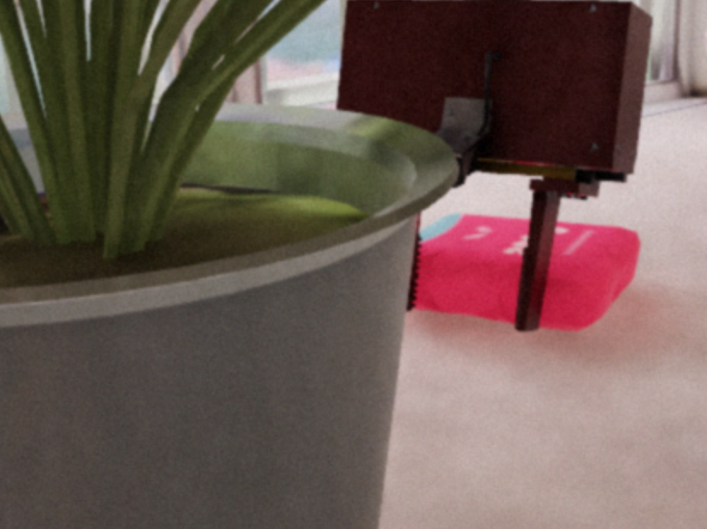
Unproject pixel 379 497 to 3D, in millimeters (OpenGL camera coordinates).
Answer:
(8, -68, -325)

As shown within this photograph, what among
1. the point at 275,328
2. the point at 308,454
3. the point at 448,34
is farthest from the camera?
the point at 448,34

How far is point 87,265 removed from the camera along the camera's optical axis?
0.297m

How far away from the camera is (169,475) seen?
0.820ft

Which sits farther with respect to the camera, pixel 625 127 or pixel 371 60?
pixel 371 60

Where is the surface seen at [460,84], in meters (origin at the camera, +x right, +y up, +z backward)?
(0.056, 0.095, -0.597)

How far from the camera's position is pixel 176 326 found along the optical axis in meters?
0.236

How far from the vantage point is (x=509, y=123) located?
58.4cm

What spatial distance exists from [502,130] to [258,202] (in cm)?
25.0

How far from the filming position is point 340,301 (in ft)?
0.866

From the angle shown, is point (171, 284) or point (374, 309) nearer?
point (171, 284)

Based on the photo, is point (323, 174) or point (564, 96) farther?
point (564, 96)

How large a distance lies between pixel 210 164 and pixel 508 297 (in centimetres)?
26.4

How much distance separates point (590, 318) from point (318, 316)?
1.233 feet

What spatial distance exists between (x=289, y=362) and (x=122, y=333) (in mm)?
42

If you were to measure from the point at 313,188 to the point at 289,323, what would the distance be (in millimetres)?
137

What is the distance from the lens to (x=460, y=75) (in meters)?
0.597

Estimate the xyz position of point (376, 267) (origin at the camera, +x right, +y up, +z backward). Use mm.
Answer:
(6, -1, -274)

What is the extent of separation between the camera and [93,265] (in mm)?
296

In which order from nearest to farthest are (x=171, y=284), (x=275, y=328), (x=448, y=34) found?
(x=171, y=284) → (x=275, y=328) → (x=448, y=34)

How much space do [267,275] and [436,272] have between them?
402 millimetres

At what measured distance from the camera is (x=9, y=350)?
0.747 feet

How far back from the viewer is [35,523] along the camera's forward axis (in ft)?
0.808
